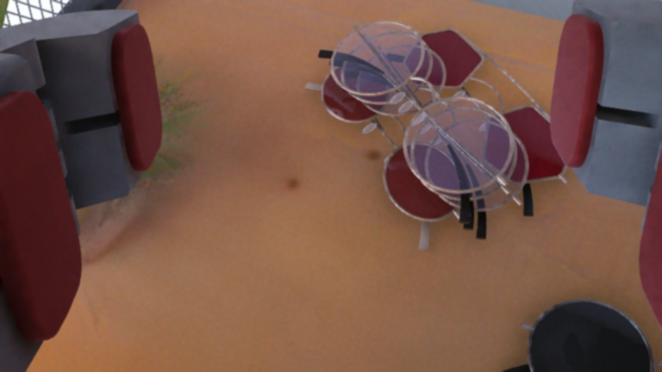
### Where along the depth axis is the spot at pixel (481,235), counting from the camera (cm)?
~27.2 cm.

### What is the distance between the camera and the round wire glasses at (456,163) (cm)?
~25.6 cm.

### What's farther from the viewpoint: the spot at pixel (64,139) or the spot at pixel (510,133)?
The spot at pixel (510,133).

### How far apart are the round wire glasses at (456,163) and the spot at pixel (64,139) in real space, point to point (cm)?
~18.4 cm.

### What depth would a depth sensor at the camera report for the spot at pixel (122,155) (cm)?
~11.6 cm.

